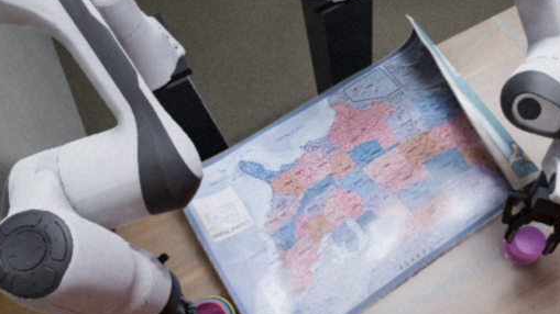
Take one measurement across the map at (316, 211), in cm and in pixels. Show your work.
Actual size ~ 60.0 cm
Edges: (221, 281), (477, 96)
Size in the image = sqrt((477 - 221)**2 + (281 - 96)**2) = 316 px
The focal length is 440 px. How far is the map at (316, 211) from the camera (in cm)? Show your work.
Depth = focal length * actual size / size in the image = 440 * 60.0 / 316 = 83.5 cm
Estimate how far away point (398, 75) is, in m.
0.977
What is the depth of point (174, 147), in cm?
42.5
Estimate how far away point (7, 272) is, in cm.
34.3
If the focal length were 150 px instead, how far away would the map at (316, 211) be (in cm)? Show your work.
Depth = focal length * actual size / size in the image = 150 * 60.0 / 316 = 28.5 cm
